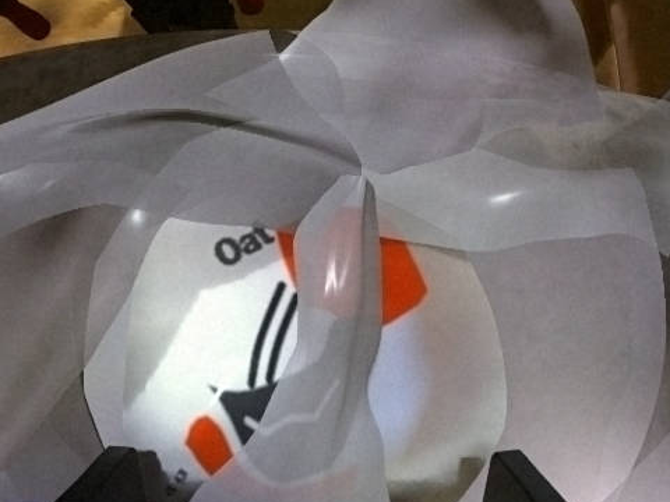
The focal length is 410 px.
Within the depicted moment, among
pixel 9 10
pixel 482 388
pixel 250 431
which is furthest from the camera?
pixel 9 10

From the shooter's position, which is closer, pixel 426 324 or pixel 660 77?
pixel 426 324

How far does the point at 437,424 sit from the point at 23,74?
19.6cm

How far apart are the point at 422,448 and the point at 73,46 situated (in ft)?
0.620

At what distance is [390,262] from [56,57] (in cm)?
14.5

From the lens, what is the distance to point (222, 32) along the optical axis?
0.124 metres

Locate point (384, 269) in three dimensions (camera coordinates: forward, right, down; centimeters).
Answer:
(10.6, 1.3, 0.5)

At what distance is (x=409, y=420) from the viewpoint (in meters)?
0.107

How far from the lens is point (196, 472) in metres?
0.092

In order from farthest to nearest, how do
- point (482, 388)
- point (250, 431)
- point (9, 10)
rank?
1. point (9, 10)
2. point (482, 388)
3. point (250, 431)

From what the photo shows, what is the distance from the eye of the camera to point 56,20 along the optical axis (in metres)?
0.933

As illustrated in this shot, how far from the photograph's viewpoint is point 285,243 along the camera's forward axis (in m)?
0.101

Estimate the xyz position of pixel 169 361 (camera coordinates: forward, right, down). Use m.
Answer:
(0.095, -0.042, 0.028)

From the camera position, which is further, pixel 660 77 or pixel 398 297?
pixel 660 77

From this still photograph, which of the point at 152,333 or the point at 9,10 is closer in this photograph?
the point at 152,333

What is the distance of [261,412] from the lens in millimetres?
95

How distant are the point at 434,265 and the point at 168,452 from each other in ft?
0.291

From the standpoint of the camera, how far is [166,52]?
12.0cm

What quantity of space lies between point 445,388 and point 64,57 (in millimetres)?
176

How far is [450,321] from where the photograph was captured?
0.363 feet

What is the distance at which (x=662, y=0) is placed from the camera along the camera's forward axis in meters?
0.207

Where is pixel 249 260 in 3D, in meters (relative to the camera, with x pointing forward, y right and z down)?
(0.100, -0.021, 0.002)

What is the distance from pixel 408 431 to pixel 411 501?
3.0 centimetres
